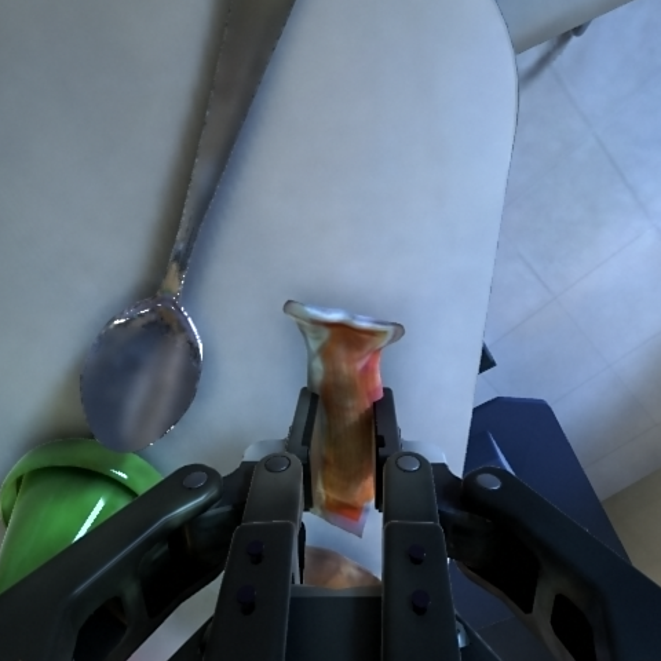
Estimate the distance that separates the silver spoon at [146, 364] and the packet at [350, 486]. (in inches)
3.4 inches
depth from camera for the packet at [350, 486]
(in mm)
154 millimetres
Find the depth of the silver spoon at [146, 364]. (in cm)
16.6 centimetres
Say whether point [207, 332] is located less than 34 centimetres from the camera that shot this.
yep
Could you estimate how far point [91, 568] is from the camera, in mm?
86 millimetres
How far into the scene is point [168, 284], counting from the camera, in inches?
5.9 inches
